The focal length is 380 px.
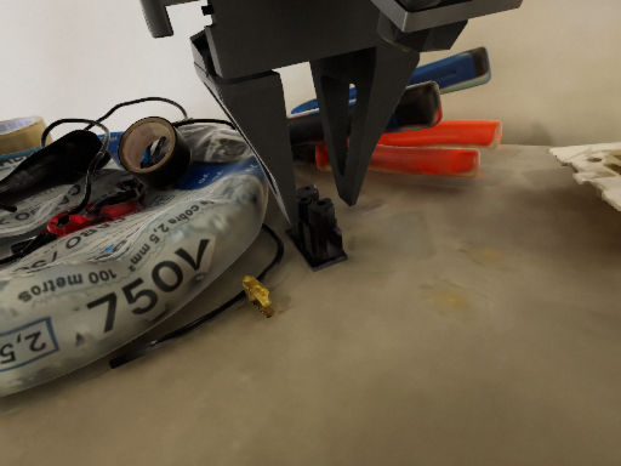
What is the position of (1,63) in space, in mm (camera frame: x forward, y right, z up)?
(649, -527, 289)

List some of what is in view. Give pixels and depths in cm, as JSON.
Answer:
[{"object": "black electrical tape roll", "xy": [125, 149], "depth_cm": 24.1}, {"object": "gold terminal clip", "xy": [251, 288], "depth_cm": 15.6}, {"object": "black socket insert", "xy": [311, 234], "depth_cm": 17.4}, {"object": "black cable", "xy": [200, 322], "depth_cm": 15.3}]

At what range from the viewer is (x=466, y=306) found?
0.471 ft

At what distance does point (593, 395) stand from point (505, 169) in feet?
0.52

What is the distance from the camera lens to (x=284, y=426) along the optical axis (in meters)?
0.11

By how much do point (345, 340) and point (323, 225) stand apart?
0.05 metres

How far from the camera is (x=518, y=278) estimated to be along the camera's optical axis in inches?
5.99

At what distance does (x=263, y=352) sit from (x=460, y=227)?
0.11 metres

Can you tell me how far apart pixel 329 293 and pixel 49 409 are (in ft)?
0.36

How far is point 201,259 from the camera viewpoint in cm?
16.2

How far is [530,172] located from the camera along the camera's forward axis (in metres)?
0.23

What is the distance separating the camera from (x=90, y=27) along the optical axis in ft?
1.57

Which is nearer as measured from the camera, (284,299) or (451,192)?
(284,299)

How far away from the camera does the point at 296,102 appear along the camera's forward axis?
37.6 cm

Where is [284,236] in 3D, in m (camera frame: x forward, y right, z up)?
(0.206, -0.014, -0.002)

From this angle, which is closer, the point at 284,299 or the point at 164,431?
the point at 164,431

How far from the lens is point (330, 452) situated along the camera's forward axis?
10.5 centimetres

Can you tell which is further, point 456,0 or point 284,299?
point 284,299
